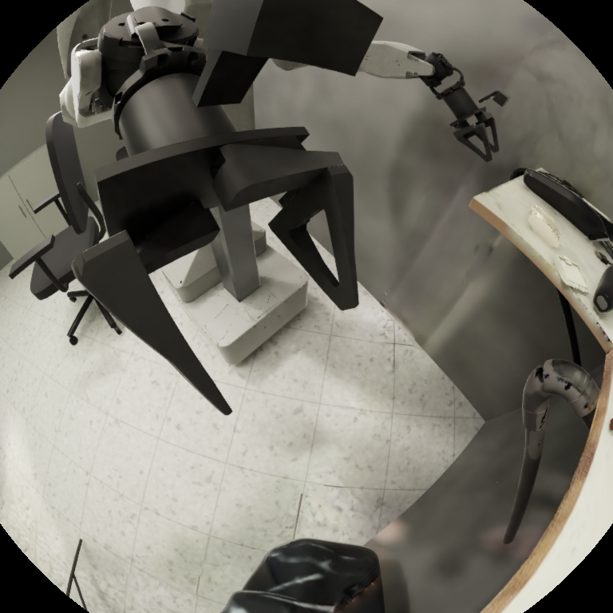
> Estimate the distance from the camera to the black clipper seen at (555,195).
~23.3 cm
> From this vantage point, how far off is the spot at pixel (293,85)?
~100.1 cm
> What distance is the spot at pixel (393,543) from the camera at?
~59.0 cm
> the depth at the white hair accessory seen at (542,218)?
~20.1 cm
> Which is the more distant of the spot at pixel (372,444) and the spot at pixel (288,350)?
the spot at pixel (288,350)
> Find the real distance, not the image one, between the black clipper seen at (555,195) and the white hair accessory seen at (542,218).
~12.4 cm
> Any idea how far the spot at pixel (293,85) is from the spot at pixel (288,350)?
~137.2 cm
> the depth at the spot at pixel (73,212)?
~68.5 cm
